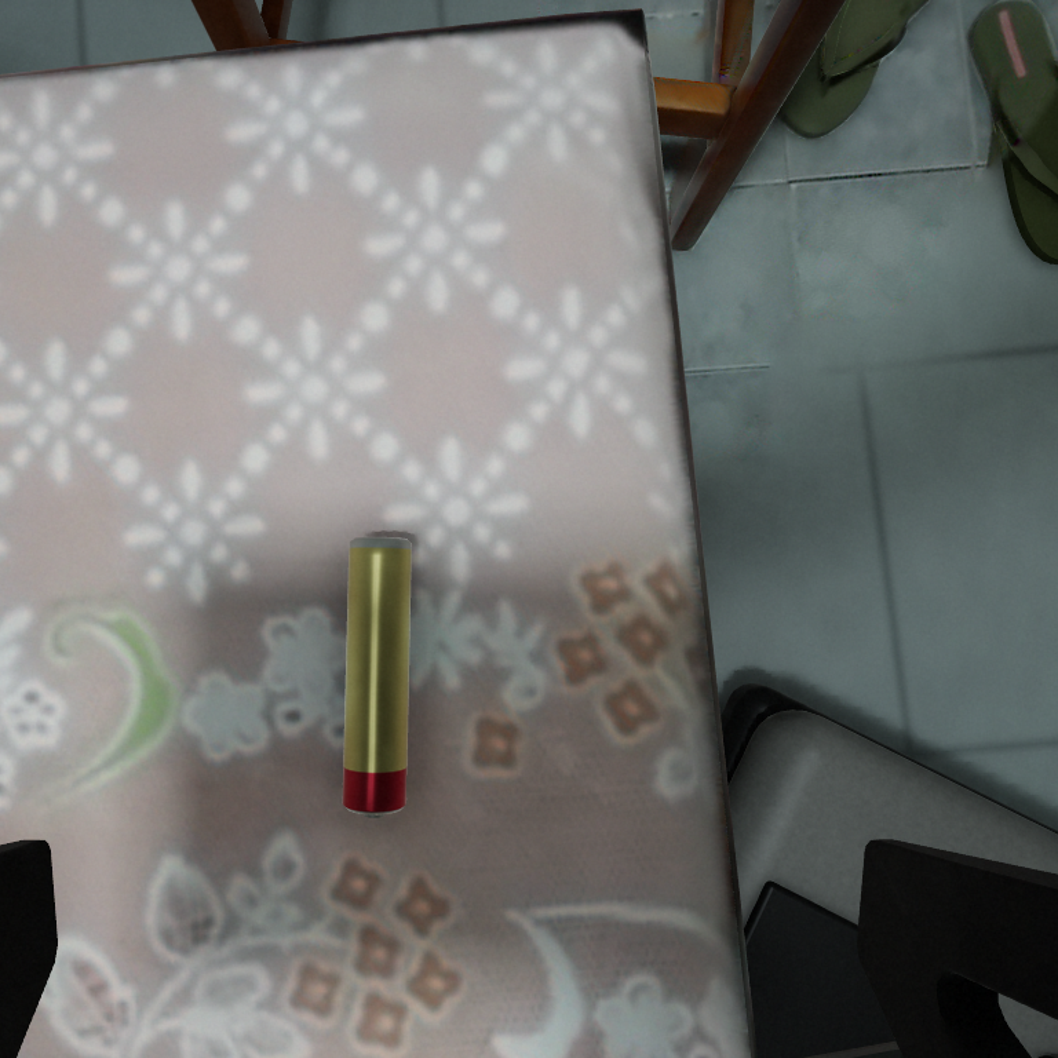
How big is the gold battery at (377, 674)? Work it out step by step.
True span ≈ 4.4 cm
Endpoints: (373, 818), (381, 537)
Span in pixels = √((381 - 373)² + (818 - 537)²) = 281 px
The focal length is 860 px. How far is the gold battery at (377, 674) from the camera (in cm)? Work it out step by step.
Depth = focal length · true span / span in pixels = 860 · 4.4 / 281 = 13.5 cm
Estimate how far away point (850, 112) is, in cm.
92.5
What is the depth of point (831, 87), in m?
0.928
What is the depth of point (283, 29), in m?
0.793
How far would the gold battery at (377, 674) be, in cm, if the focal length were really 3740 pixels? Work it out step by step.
Depth = focal length · true span / span in pixels = 3740 · 4.4 / 281 = 58.6 cm
